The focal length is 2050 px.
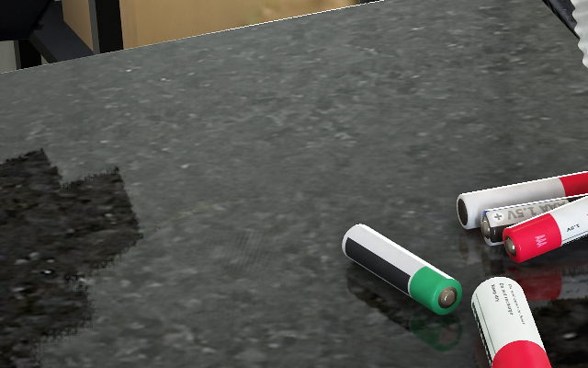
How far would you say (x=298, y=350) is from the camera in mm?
532

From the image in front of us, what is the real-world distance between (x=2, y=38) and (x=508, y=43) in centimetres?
17.8

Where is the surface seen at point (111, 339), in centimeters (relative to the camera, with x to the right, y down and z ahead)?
(-4.8, 4.1, 54.2)

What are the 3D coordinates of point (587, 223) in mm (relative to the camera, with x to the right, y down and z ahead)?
(81, 11, 567)

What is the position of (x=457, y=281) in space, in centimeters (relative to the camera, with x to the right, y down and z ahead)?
(4.5, 2.7, 56.3)

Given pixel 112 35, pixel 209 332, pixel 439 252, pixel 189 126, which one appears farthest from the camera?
pixel 112 35

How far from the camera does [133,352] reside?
535 millimetres

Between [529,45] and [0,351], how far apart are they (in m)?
0.261

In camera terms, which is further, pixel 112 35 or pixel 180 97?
pixel 112 35

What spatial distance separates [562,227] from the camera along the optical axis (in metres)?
0.565

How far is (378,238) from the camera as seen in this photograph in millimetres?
564

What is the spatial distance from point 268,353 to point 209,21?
6.086ft

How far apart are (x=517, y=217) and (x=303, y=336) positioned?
7.7cm

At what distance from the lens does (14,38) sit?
69.3 cm

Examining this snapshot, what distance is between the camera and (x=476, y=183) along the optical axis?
62.0 centimetres

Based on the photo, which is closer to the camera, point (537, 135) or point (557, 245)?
point (557, 245)

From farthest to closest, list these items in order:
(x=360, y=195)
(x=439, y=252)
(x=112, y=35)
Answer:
(x=112, y=35) → (x=360, y=195) → (x=439, y=252)

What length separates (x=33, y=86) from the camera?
2.333 ft

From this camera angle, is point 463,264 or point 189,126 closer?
point 463,264

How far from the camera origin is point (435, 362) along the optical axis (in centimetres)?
52.3

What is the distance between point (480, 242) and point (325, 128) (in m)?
0.098

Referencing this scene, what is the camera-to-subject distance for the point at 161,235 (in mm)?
599

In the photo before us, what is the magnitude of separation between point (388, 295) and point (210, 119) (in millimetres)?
141
